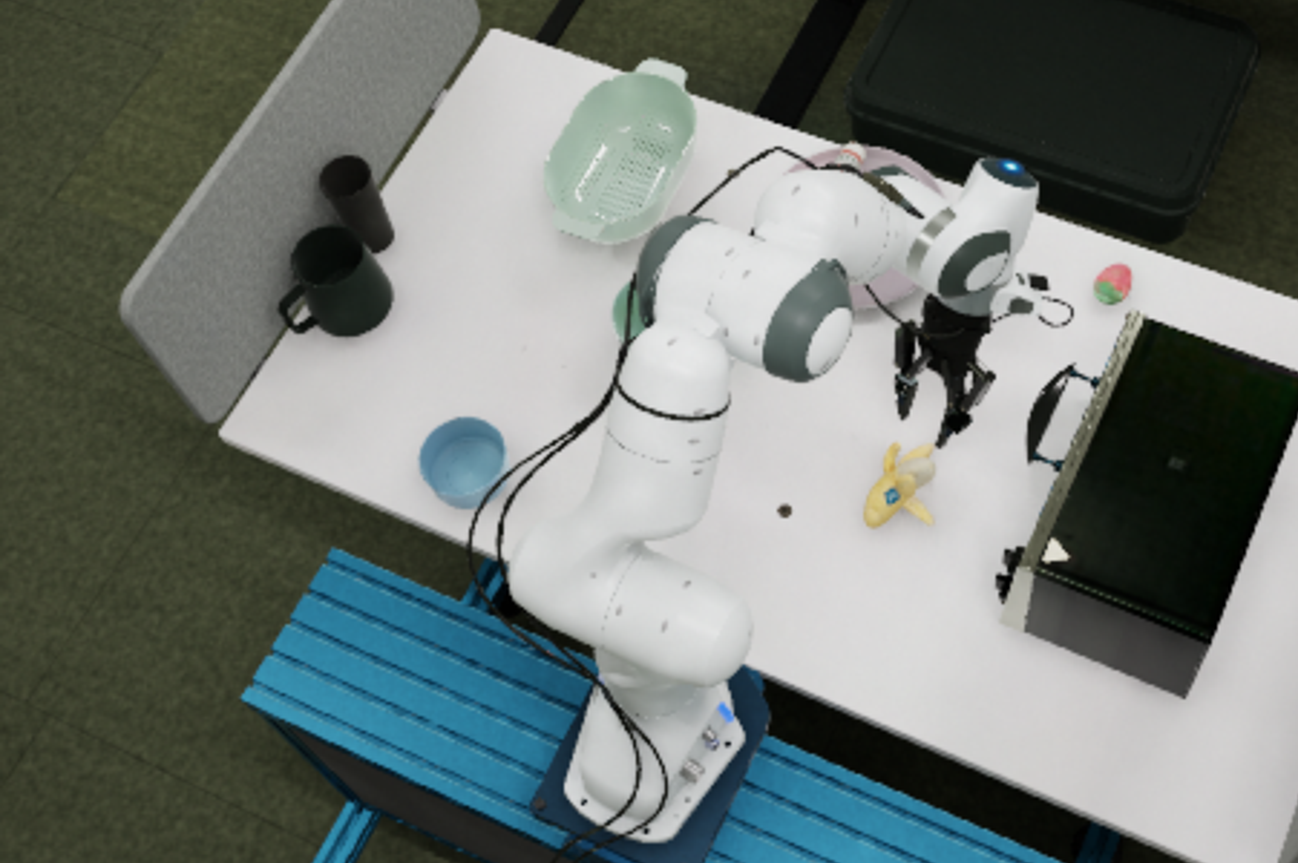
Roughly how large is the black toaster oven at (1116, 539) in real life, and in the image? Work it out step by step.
Actual size ~ 40.5 cm
Edges: (1073, 652), (1195, 334)
Size in the image = sqrt((1195 - 1073)**2 + (652 - 334)**2) = 341 px
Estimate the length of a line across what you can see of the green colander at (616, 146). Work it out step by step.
Actual size ~ 18.7 cm
Edges: (567, 122), (681, 179)
Size in the image = sqrt((681 - 567)**2 + (179 - 122)**2) = 127 px
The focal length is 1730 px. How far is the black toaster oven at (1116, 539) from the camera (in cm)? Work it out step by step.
Distance = focal length * actual size / size in the image = 1730 * 40.5 / 341 = 205.5 cm
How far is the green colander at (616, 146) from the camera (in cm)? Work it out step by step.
Distance = focal length * actual size / size in the image = 1730 * 18.7 / 127 = 254.7 cm
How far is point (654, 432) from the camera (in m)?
1.553
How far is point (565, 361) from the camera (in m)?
2.353
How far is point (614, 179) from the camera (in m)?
2.483
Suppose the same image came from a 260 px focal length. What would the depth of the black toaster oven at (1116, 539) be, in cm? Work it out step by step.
Distance = focal length * actual size / size in the image = 260 * 40.5 / 341 = 30.9 cm
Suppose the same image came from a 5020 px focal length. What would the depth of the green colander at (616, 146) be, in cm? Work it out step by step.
Distance = focal length * actual size / size in the image = 5020 * 18.7 / 127 = 739.2 cm
